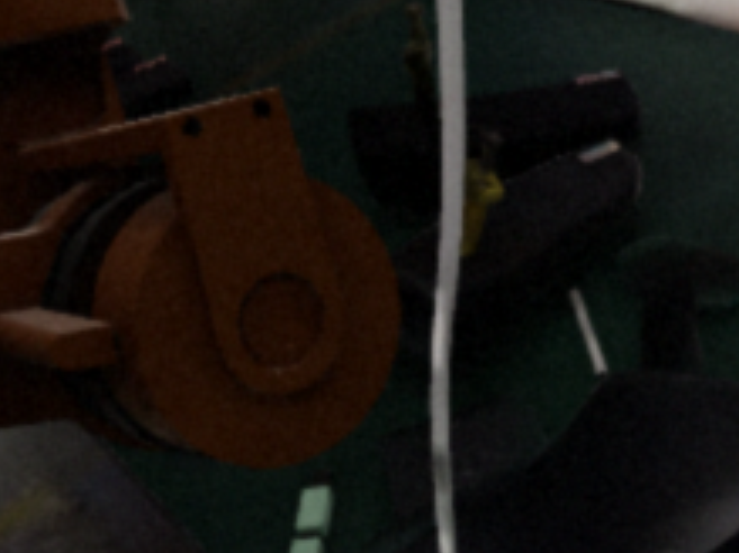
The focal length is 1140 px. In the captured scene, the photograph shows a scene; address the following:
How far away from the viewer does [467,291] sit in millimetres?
590

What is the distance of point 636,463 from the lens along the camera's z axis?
0.50m

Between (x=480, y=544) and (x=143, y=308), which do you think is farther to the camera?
(x=480, y=544)

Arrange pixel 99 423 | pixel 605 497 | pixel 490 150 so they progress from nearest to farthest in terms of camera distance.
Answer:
1. pixel 99 423
2. pixel 605 497
3. pixel 490 150

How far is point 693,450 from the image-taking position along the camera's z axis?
487 millimetres

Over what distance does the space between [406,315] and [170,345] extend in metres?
0.34

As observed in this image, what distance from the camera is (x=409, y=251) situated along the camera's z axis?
0.61 metres

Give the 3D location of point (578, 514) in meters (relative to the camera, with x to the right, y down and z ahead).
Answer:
(0.091, 0.103, 0.491)

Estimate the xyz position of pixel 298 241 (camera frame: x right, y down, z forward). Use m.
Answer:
(-0.017, -0.009, 0.281)

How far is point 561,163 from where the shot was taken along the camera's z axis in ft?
2.24

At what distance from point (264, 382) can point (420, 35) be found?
1.554 ft

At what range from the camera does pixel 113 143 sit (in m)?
0.29

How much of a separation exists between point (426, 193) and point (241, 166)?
0.48 metres

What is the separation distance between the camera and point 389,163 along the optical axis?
726mm

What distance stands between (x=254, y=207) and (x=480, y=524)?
28.6 cm

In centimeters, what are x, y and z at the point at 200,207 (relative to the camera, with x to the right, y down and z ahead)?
(-3.9, -1.6, 26.7)

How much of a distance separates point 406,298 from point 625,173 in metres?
0.17

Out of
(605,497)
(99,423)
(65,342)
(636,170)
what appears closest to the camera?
(65,342)

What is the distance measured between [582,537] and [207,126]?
287 millimetres

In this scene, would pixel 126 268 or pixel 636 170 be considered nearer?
pixel 126 268

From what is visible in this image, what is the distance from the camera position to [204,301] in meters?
0.27

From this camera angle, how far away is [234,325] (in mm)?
272
